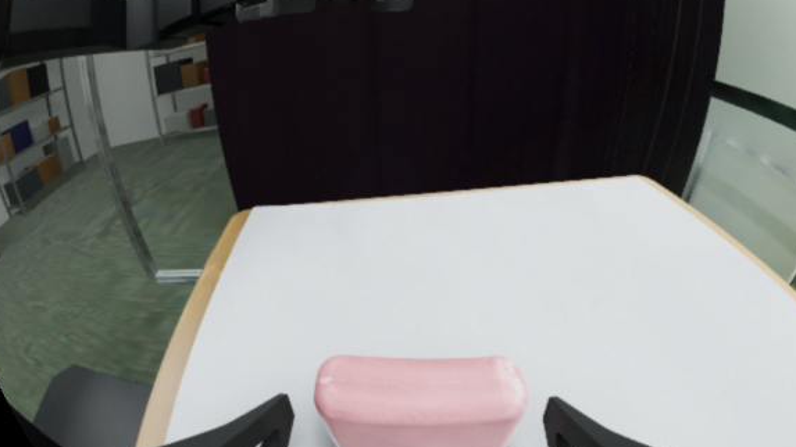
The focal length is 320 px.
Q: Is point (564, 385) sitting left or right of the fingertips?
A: right
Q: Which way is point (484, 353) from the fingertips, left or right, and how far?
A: right by 37mm
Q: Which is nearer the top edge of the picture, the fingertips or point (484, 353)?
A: point (484, 353)
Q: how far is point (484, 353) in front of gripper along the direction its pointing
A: 67mm
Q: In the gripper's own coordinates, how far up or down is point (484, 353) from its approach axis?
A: down by 23mm
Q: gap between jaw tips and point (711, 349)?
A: 206mm
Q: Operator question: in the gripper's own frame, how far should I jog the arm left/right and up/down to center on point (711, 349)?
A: right by 200mm / down by 33mm
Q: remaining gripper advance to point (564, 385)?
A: 40mm
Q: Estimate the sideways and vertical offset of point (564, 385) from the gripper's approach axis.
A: right by 80mm / down by 31mm
